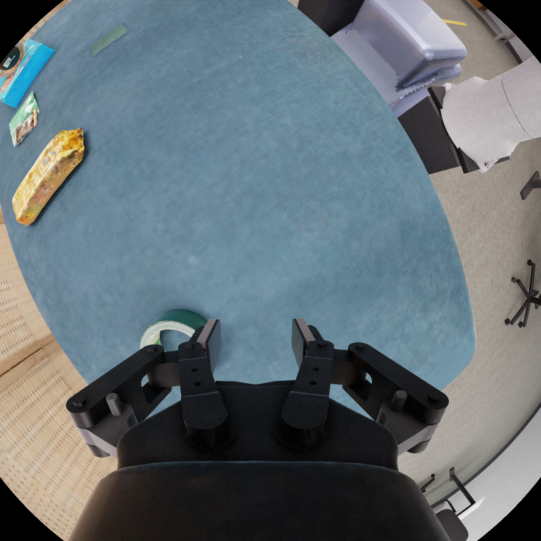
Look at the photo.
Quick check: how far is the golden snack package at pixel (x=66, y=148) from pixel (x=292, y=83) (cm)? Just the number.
34.5
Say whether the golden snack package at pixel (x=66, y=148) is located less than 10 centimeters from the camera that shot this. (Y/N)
N
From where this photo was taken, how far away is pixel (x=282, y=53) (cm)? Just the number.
24.9
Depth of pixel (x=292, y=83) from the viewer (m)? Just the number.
0.260
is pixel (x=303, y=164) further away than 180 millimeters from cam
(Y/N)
Y
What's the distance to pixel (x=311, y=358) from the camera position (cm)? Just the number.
8.8
